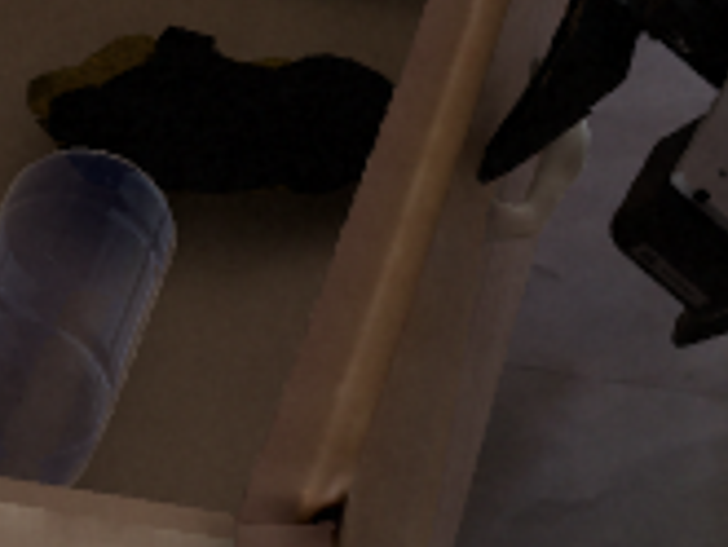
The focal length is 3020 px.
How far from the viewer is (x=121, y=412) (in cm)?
106.2

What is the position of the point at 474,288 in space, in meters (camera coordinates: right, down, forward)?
(0.035, 0.005, 0.971)

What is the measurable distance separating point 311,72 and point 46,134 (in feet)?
0.37

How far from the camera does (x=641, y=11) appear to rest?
878 millimetres

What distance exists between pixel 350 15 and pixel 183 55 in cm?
13.0

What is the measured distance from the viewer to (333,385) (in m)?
0.78

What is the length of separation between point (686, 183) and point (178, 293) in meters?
0.34

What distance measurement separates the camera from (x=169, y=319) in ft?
3.64

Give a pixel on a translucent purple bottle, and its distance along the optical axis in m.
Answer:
[63,262], 1.028 m

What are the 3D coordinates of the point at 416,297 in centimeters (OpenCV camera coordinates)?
(1.4, 0.7, 82.4)

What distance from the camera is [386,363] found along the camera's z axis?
2.594 ft

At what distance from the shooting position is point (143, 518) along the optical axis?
2.530 ft

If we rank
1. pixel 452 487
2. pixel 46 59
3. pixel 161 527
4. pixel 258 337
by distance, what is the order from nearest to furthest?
pixel 161 527 → pixel 452 487 → pixel 258 337 → pixel 46 59

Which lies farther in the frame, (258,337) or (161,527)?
(258,337)

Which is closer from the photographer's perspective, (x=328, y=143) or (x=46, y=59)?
(x=328, y=143)

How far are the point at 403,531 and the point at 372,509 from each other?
0.08 metres

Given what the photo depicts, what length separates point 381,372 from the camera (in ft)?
2.58

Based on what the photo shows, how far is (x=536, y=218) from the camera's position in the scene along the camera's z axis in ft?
3.21
